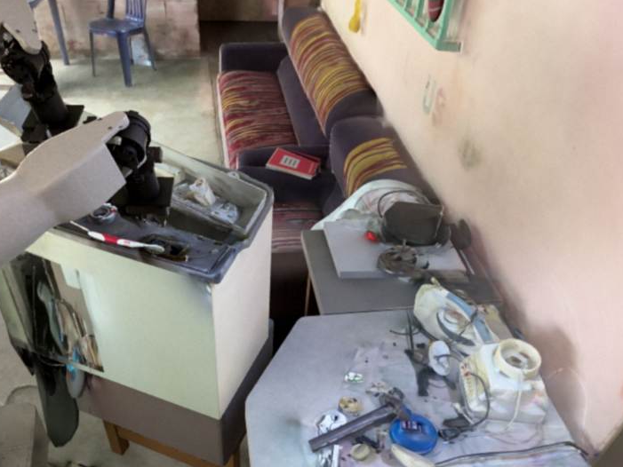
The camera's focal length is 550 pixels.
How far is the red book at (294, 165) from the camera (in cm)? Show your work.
True size ~ 24.1 cm
Opposite edges: (271, 157), (315, 172)
Size in the image = sqrt((315 - 271)**2 + (172 - 157)**2) = 46 px
Distance = focal length * true size / size in the image = 550 * 24.1 / 46 = 288.2 cm
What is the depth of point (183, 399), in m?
1.452
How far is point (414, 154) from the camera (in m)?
2.426
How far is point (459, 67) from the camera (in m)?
1.957
